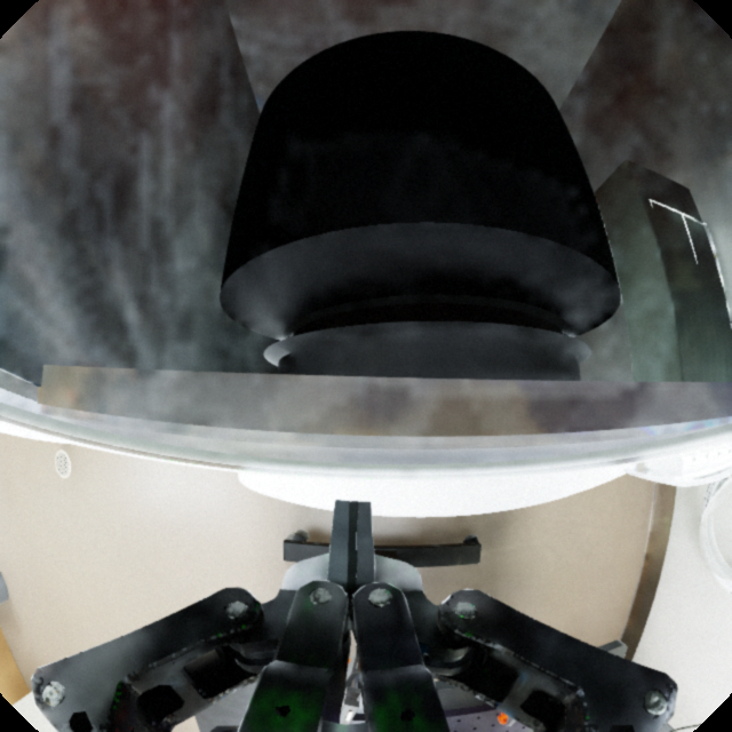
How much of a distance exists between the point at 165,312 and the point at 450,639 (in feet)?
1.37

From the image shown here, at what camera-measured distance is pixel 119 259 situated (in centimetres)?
26.0

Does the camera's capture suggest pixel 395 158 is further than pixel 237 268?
No

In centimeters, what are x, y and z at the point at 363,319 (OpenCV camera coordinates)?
(-0.3, -4.3, 31.2)

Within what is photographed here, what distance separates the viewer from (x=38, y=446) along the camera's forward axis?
3.363 ft

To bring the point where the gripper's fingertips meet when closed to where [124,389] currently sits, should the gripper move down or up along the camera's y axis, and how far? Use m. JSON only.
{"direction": "up", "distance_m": 0.040}

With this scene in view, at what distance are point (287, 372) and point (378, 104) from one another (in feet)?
1.01

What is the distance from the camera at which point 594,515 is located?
100.2 centimetres

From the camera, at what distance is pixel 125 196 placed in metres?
0.25

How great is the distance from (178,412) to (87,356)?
0.15 meters

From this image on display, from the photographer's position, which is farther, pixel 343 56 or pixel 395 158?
pixel 343 56

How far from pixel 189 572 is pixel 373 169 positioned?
1.35m

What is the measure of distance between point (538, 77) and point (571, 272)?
1.724 ft

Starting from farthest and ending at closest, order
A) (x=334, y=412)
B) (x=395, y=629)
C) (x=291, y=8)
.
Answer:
(x=291, y=8)
(x=334, y=412)
(x=395, y=629)

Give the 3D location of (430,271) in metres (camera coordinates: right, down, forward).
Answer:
(0.058, -0.084, 0.290)

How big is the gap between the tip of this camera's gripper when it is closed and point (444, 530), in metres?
1.05

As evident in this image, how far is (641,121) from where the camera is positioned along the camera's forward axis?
29.6 centimetres

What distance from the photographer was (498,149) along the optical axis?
0.824 feet

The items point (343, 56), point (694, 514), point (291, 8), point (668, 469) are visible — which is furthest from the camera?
point (694, 514)

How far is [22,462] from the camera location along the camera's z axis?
39.75 inches

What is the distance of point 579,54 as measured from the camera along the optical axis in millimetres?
347

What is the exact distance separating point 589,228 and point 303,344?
32.3 cm

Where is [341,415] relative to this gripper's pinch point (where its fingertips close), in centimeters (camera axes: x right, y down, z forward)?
(-0.9, -2.9, 6.1)

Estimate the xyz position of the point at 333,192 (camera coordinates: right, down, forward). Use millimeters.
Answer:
(-28, -149, 264)

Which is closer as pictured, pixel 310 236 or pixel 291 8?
pixel 310 236

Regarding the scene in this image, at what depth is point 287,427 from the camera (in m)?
0.17

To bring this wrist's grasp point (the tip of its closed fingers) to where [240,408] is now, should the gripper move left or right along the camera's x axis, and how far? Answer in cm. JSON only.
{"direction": "left", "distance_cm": 6.3}
